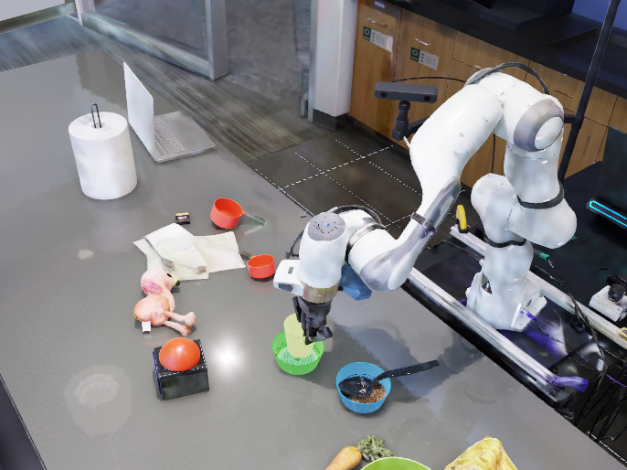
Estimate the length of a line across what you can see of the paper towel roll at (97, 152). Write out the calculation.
Physical size ≈ 17.2 cm
Edge pixels: (75, 157), (131, 145)
Size in pixels = √((131 − 75)² + (157 − 145)²) = 57 px
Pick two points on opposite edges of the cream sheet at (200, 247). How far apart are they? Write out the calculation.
Physical size ≈ 26.2 cm
Edge pixels: (147, 264), (234, 237)
Size in pixels = √((234 − 147)² + (264 − 237)²) = 91 px
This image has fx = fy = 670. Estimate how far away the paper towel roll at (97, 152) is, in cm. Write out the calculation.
Distance = focal length × physical size / size in pixels = 670 × 17.2 / 57 = 202.2 cm
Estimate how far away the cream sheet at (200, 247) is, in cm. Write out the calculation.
Distance = focal length × physical size / size in pixels = 670 × 26.2 / 91 = 192.9 cm
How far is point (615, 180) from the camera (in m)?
1.982
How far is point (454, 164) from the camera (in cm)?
123.4
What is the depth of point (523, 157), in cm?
139.9
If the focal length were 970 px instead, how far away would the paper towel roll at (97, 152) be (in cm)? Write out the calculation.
Distance = focal length × physical size / size in pixels = 970 × 17.2 / 57 = 292.7 cm
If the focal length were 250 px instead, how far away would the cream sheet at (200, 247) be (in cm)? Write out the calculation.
Distance = focal length × physical size / size in pixels = 250 × 26.2 / 91 = 72.0 cm
